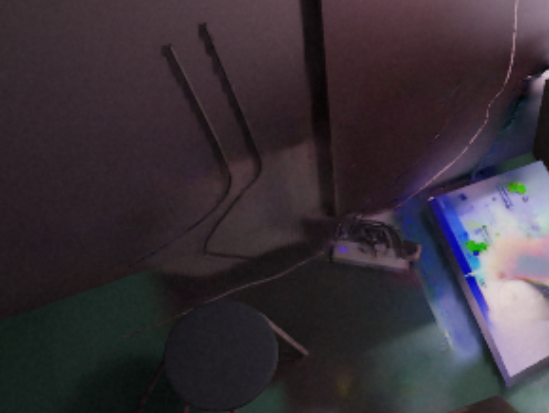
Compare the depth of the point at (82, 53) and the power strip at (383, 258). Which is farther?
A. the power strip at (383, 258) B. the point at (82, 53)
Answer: A. the power strip at (383, 258)
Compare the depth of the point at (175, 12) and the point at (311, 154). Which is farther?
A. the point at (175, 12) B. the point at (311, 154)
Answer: B. the point at (311, 154)
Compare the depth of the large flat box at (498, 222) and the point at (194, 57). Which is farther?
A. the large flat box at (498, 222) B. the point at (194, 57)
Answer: A. the large flat box at (498, 222)
